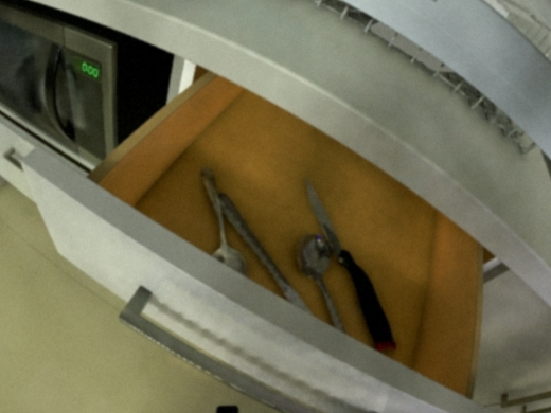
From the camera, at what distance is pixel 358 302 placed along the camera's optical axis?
1.176 feet

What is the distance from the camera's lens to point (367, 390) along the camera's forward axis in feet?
0.676

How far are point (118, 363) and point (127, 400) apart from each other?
0.110 metres

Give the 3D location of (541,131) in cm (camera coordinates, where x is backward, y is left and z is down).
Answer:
(-34.3, -36.5, -10.4)

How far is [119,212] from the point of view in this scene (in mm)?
185

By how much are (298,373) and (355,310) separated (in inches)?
5.46

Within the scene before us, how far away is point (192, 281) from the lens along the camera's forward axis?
0.184m

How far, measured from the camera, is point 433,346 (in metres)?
0.326

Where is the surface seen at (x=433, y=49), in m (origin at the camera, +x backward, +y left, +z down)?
(-0.344, -0.197, -0.191)

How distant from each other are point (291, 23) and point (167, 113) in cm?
16.6

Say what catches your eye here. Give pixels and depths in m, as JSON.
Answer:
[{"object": "table knife", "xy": [287, 290], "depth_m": 0.330}, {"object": "drawer", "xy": [119, 236], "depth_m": 0.185}, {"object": "microwave door", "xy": [0, 51], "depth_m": 0.436}, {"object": "kitchen knife", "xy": [378, 318], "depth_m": 0.344}]

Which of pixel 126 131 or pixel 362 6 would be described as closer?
pixel 362 6

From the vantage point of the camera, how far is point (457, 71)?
1.147ft

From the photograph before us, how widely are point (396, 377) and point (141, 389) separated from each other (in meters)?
0.819

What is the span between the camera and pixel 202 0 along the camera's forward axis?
11.48 inches

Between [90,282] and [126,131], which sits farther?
[90,282]

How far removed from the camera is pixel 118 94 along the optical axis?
0.438 metres

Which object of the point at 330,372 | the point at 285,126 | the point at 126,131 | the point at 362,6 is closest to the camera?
the point at 330,372
